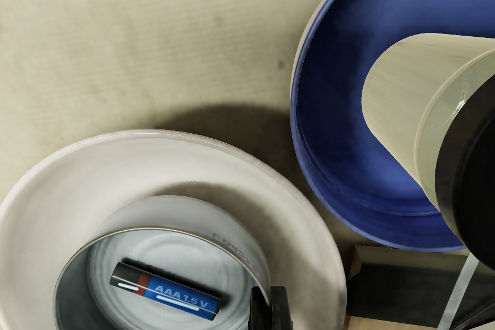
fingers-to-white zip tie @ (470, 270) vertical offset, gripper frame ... 4 millimetres up
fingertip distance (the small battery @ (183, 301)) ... 37 millimetres
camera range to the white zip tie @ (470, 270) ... 198 millimetres
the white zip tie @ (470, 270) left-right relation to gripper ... right
